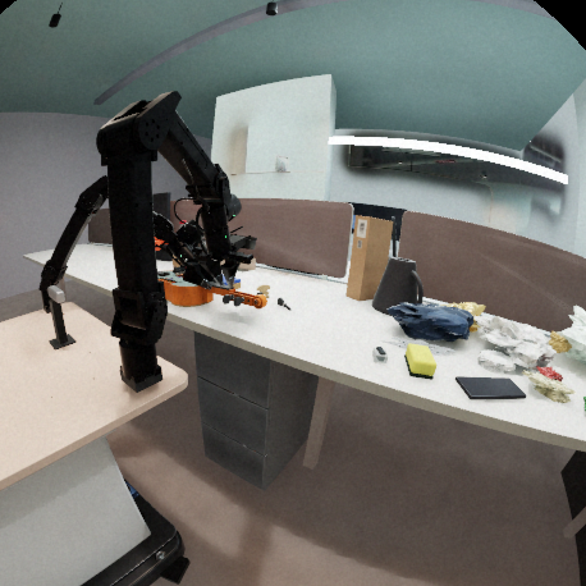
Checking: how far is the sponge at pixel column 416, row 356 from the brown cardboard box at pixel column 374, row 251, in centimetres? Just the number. 51.0
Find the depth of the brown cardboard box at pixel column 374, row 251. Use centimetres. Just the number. 94.0
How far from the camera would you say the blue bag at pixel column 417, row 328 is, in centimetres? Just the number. 65.2
